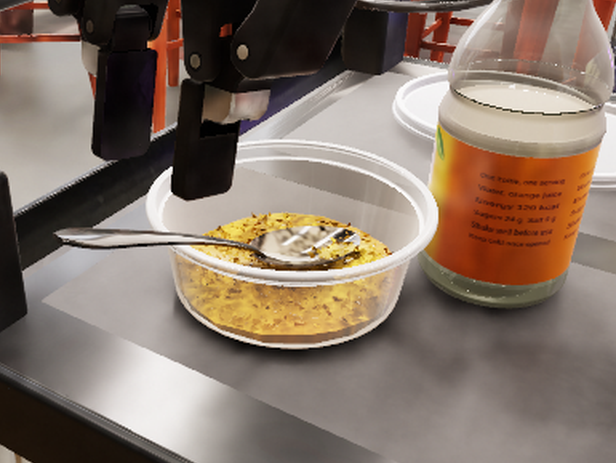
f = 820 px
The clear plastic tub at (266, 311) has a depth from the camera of 30.7 cm.
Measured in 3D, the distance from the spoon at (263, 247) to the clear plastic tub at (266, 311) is 5.0 cm.
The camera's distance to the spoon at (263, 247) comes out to 35.2 cm.
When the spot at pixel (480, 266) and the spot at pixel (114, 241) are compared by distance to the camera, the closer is the spot at pixel (114, 241).
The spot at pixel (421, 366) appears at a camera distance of 31.8 cm.
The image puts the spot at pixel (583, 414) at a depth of 30.2 cm.
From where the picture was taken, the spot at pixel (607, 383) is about 31.8 cm away.
